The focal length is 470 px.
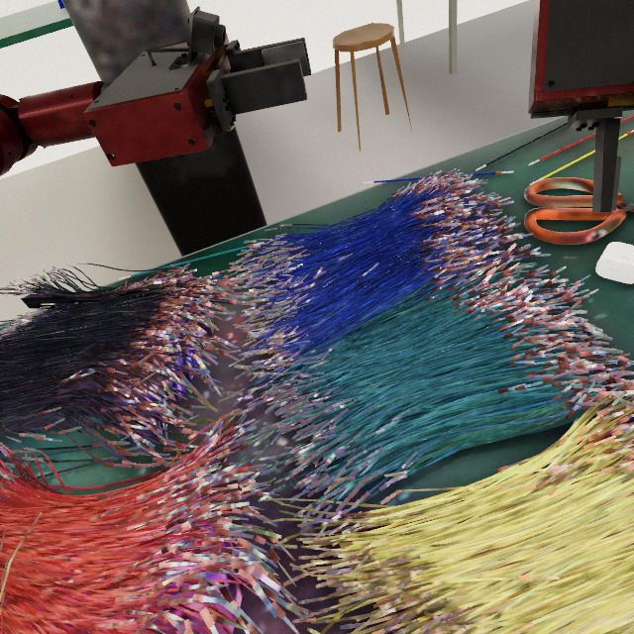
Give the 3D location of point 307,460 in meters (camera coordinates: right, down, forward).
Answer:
(-0.006, 0.091, 0.298)

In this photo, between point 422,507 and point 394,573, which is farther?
point 422,507

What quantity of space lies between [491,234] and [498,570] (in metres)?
0.266

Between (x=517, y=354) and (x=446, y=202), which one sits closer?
(x=517, y=354)

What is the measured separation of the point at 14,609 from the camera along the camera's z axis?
0.803 ft

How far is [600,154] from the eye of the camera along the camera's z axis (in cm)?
33.2

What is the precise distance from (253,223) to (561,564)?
71.1 centimetres

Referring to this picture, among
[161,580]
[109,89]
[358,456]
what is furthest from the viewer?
[109,89]

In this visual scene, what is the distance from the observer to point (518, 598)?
0.219 metres

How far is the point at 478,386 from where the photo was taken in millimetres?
296

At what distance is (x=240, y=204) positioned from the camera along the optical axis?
80.6cm

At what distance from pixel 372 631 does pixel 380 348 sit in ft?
0.578

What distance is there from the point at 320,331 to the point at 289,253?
0.109m

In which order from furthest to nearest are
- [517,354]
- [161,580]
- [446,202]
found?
[446,202], [517,354], [161,580]

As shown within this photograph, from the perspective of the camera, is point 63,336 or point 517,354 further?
point 63,336

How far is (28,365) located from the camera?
376mm

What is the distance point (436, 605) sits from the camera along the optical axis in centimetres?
22.6

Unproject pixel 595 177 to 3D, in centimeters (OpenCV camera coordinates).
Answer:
(20.5, -10.2, 34.6)

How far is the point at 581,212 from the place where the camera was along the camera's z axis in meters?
0.416

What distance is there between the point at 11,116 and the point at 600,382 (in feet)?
1.681

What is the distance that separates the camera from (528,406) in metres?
0.283

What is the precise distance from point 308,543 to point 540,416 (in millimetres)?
155

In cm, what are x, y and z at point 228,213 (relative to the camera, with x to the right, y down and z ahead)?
(-15.2, -17.8, 80.9)
